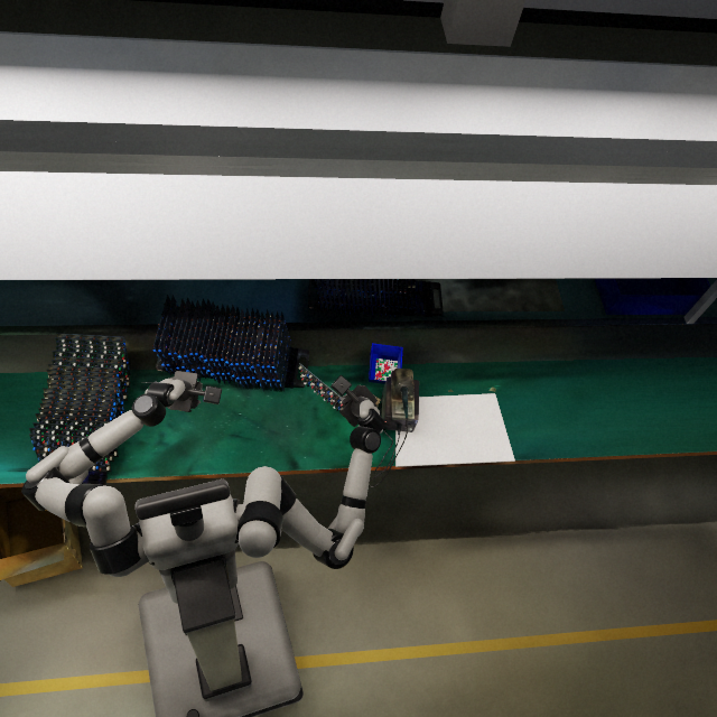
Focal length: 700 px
| pixel (x=441, y=670) z distance from camera | 2.6 metres |
| the circuit board panel at (x=315, y=385) ↔ the blue parts bin at (x=387, y=353) distance | 0.4 metres |
| distant one of pixel (x=248, y=631), pixel (x=533, y=262) | pixel (x=248, y=631) |
| range pixel (x=248, y=631) to pixel (x=533, y=262) | 1.6 metres |
| estimated 3D distance, pixel (x=439, y=440) to pixel (x=233, y=390) | 0.7 metres |
| the blue parts bin at (x=387, y=353) depth estimate | 2.4 metres |
| est. distance pixel (x=622, y=341) to pixel (x=441, y=670) | 1.4 metres |
| pixel (x=622, y=341) vs the circuit board panel at (x=315, y=385) farther | pixel (x=622, y=341) |
